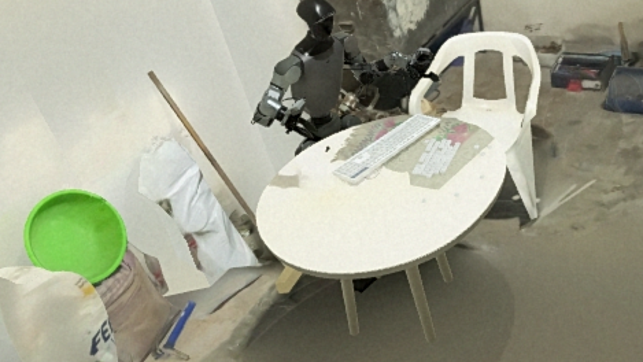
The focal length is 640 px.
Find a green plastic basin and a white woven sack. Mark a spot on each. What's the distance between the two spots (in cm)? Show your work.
Green plastic basin: pixel (69, 235), depth ≈ 267.6 cm
White woven sack: pixel (221, 244), depth ≈ 285.3 cm
Difference across the image ≈ 60.0 cm
Depth difference = 285.3 − 267.6 = 17.7 cm
Straight-line distance = √(difference across the image² + depth difference²) = √(60.0² + 17.7²) = 62.6 cm
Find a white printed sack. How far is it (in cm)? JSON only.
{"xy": [58, 302], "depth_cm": 223.4}
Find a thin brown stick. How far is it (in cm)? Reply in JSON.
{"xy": [173, 106], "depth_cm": 271.2}
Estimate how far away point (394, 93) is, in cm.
413.5
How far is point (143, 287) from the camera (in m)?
2.756
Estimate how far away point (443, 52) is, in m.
3.107
